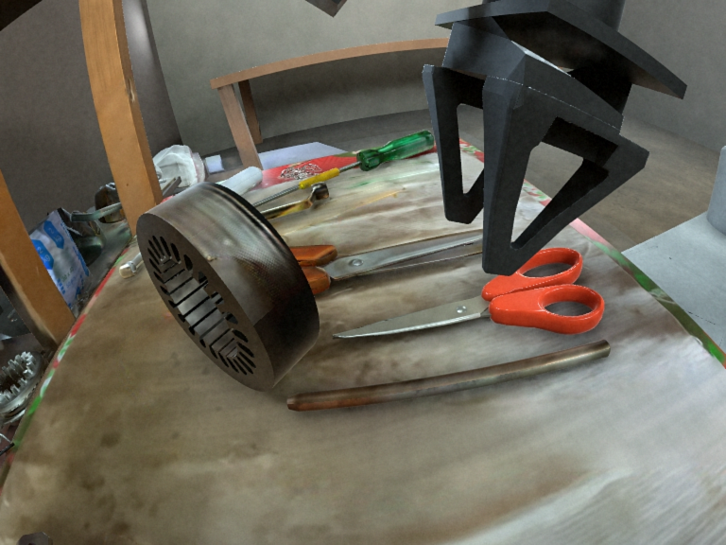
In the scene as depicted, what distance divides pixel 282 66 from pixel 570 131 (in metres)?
1.723

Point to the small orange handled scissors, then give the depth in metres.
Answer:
[529,293], 0.180 metres

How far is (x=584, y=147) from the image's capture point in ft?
0.346

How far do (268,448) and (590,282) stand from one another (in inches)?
7.92

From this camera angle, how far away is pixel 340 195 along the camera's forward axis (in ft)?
1.175

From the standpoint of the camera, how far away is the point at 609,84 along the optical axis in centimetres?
10.3

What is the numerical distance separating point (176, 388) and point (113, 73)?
0.494 m

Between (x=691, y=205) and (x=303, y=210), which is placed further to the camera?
(x=691, y=205)

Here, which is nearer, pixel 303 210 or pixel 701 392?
pixel 701 392

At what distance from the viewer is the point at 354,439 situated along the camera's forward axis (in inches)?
5.54

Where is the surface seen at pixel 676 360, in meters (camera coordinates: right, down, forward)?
(0.160, 0.045, 0.133)

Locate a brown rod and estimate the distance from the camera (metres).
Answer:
(461,377), 0.149 metres

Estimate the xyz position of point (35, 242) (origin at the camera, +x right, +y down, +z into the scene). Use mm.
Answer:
(-515, -47, 407)

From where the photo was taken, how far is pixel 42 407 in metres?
0.166

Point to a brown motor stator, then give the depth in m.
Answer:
[250,300], 0.119 m

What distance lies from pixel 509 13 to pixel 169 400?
0.739 ft

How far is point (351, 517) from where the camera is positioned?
4.42 inches

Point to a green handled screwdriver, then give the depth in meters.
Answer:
(398,151), 0.412 meters

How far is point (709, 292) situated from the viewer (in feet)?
0.784

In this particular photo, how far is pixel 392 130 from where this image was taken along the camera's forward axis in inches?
74.93

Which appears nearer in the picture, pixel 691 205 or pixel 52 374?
pixel 52 374

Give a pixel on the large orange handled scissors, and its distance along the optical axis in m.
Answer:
(440,247), 0.239 m
